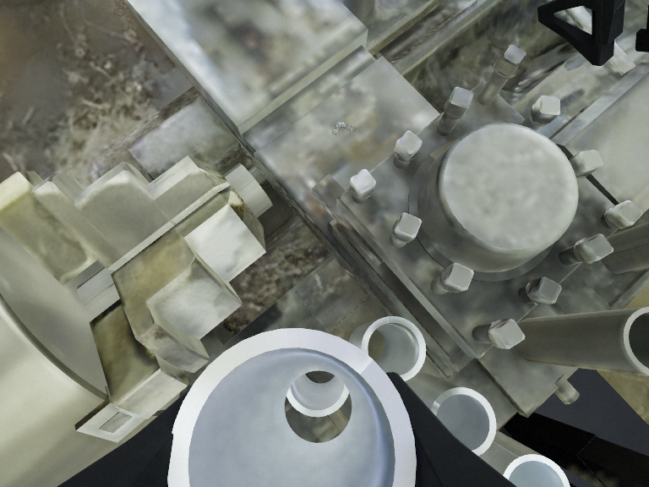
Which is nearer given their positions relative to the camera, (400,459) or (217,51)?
(400,459)

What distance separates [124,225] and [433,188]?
0.705 ft

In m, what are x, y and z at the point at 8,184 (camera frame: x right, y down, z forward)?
(-0.215, -0.040, 0.282)

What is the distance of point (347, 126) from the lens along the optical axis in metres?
0.455

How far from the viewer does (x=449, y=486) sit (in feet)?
0.204

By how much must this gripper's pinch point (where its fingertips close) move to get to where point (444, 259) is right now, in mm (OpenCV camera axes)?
(89, -28, 177)

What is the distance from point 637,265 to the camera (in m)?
0.423

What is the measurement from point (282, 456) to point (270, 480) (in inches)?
1.51

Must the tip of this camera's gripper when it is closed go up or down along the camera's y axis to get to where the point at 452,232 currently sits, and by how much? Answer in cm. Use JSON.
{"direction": "up", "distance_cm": 4.7}

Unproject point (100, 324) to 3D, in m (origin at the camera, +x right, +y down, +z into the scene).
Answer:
(-0.158, 0.057, 0.293)

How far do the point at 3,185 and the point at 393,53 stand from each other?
18.62 inches

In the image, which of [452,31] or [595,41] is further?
[452,31]

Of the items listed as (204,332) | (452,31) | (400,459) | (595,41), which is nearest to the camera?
(400,459)

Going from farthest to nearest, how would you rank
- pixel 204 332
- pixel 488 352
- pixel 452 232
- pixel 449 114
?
pixel 488 352 → pixel 204 332 → pixel 449 114 → pixel 452 232

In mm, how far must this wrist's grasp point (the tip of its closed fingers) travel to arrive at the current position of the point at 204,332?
220

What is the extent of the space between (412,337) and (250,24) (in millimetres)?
395

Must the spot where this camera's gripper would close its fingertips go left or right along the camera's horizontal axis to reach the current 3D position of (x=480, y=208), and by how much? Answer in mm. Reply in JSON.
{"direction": "right", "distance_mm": 101}

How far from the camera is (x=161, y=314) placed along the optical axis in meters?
0.276

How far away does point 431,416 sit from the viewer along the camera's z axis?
84 millimetres

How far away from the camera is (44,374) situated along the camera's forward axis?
233mm

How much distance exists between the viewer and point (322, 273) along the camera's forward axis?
0.489 metres

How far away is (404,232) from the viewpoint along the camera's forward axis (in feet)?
0.833

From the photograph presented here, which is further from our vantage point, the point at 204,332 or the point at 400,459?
the point at 204,332

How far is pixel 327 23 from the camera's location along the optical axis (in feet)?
1.566

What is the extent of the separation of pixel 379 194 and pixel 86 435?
247 mm

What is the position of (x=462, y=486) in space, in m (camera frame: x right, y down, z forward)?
(0.021, 0.036, 0.062)

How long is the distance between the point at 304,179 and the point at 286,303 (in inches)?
5.79
